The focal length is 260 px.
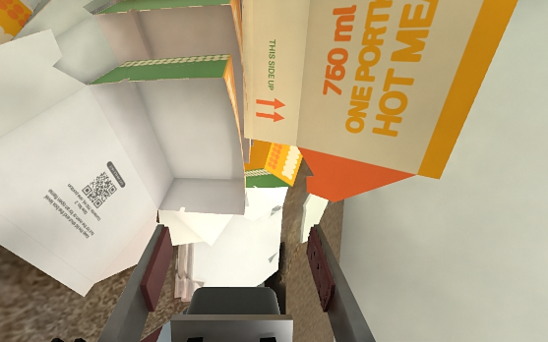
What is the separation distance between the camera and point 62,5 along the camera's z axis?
15.4 centimetres

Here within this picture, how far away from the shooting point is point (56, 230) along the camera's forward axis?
19.4cm

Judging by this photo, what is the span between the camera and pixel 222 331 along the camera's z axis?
53 millimetres

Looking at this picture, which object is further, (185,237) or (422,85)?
(185,237)

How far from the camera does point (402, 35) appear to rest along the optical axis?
19.8 centimetres

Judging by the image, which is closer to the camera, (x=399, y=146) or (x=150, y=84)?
(x=399, y=146)

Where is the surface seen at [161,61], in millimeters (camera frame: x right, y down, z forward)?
(-102, -97, 231)

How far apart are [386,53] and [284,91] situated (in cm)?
8.4

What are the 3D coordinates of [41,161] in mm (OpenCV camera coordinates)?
(-176, -7, 175)

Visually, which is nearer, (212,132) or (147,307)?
(147,307)

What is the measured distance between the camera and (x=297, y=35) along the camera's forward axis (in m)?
0.231

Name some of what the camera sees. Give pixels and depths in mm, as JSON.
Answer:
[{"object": "open meal box", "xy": [68, 141], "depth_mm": 191}]

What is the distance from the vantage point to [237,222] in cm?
53.7

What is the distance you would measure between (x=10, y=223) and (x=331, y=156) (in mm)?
266

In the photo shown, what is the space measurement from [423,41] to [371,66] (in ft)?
0.108

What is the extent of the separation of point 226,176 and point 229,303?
0.283m

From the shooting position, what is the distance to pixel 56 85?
172 mm

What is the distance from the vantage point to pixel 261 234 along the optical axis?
608 mm
